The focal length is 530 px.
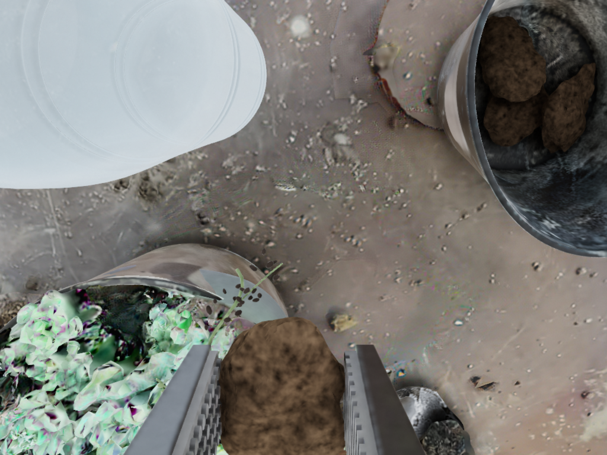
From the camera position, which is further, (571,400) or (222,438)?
(571,400)

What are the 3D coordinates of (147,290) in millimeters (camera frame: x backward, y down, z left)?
(-201, 24, 59)

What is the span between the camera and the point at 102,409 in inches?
7.07

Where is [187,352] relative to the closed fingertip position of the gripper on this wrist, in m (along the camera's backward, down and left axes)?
(-0.042, 0.000, 0.034)

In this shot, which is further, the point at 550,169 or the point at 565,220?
the point at 550,169

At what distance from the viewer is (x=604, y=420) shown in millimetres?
342

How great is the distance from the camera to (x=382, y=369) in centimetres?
12.4

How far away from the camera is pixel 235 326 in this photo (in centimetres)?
18.3

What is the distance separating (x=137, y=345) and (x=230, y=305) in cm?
4.1

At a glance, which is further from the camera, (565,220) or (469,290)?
(469,290)

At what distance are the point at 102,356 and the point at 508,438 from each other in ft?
0.867

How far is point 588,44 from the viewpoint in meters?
0.278

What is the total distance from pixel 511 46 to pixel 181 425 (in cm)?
23.9

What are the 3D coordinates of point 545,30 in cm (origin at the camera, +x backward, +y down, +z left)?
(-27.7, -10.2, -12.6)

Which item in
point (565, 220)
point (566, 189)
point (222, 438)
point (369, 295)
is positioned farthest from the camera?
point (369, 295)

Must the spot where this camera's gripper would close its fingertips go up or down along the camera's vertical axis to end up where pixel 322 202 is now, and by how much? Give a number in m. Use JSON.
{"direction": "up", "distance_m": 0.056}

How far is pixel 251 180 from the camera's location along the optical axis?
0.965ft

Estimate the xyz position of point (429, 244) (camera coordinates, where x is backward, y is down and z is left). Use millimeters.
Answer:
(-304, 10, -72)

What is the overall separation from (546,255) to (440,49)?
0.434ft

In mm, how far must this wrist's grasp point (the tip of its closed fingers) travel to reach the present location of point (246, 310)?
66

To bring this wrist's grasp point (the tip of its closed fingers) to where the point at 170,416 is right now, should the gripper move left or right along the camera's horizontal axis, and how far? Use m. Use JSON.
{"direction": "left", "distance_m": 0.021}

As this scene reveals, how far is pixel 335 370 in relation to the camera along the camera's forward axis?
0.425 ft

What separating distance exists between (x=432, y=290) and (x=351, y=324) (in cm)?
5.2

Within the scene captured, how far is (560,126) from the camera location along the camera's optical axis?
0.262 meters

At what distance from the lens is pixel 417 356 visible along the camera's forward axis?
32.3 cm

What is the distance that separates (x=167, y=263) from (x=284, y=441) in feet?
0.402

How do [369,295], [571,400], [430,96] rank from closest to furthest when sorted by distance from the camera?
[430,96]
[369,295]
[571,400]
